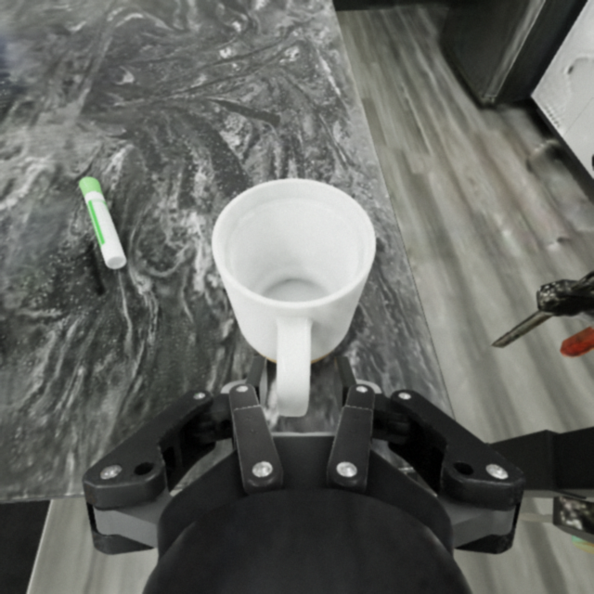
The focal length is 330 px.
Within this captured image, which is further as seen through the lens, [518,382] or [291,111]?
[518,382]

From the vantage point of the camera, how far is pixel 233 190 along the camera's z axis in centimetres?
35.3

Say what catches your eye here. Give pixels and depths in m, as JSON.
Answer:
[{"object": "green marker", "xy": [104, 218], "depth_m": 0.312}, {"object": "white mug", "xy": [272, 286], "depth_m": 0.272}]

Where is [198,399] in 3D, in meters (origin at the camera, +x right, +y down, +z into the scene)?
(-0.043, 0.045, 0.143)

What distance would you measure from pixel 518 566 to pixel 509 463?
126.5 cm

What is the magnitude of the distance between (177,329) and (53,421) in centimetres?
10.6

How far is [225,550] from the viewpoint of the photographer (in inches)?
2.26

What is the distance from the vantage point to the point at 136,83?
0.459m

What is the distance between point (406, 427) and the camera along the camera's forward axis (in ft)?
0.480

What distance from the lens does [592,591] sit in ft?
3.047

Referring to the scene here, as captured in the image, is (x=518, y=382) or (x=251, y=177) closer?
(x=251, y=177)

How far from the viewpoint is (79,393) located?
247 mm

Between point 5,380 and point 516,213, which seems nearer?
point 5,380

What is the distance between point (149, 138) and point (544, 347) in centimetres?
151.3

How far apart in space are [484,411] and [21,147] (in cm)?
140.2

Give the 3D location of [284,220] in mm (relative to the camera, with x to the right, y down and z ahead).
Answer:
(-8, -51, 218)

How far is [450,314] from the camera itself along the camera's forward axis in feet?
4.481

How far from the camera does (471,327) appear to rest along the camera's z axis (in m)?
1.336
